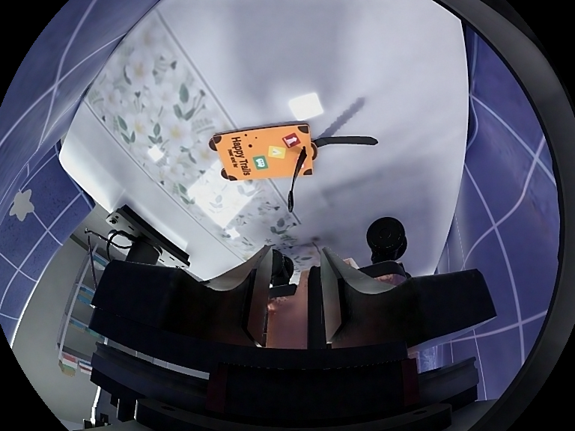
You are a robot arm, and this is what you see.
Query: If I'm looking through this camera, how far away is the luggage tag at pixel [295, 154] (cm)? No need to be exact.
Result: 22 centimeters
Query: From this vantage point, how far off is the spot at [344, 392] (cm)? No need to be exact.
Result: 2 centimeters
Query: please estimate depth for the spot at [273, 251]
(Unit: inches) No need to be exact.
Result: 15 inches
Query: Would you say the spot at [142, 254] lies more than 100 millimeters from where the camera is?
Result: yep
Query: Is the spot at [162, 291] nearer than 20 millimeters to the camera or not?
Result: nope
